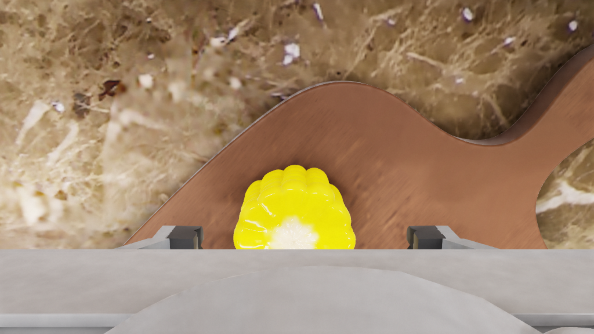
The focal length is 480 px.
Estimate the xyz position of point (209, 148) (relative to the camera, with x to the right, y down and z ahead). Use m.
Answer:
(-0.041, -0.008, 0.224)

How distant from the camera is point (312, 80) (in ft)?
0.72

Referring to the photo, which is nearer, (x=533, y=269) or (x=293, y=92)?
(x=533, y=269)

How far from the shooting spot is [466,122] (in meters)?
0.22

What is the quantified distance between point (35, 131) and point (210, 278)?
15.3cm

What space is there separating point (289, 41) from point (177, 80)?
5.3 centimetres

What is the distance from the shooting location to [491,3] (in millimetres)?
213

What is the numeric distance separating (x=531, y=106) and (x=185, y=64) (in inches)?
6.18

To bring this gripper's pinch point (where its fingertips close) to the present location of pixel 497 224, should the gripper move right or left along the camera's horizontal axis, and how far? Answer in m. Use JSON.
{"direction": "right", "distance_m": 0.086}

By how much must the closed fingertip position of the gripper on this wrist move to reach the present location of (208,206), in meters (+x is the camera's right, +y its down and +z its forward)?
(-0.042, -0.012, 0.026)

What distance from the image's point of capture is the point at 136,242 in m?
0.16

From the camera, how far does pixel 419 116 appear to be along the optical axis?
0.20m

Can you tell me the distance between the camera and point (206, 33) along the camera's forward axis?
0.21 metres

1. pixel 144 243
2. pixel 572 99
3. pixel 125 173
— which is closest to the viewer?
pixel 144 243

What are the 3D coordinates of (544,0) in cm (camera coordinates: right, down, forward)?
(10.9, -7.3, 21.3)

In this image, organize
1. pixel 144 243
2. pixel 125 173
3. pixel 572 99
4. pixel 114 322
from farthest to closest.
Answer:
pixel 125 173 > pixel 572 99 > pixel 144 243 > pixel 114 322

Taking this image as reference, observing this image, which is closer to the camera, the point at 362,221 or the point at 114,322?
the point at 114,322

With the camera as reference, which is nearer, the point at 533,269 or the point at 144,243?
the point at 533,269

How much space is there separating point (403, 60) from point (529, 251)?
0.11 metres

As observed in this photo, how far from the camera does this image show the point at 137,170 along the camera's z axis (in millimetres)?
226

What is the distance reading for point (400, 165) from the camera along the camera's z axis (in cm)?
20.9

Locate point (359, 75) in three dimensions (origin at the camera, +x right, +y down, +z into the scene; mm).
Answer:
(28, -41, 218)

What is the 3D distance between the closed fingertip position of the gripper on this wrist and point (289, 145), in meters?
0.04

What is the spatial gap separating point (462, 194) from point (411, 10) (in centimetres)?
8.4

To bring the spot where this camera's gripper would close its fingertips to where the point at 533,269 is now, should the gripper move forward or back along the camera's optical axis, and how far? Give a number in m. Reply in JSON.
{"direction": "back", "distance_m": 0.069}

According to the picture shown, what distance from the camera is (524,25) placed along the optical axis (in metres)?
0.21
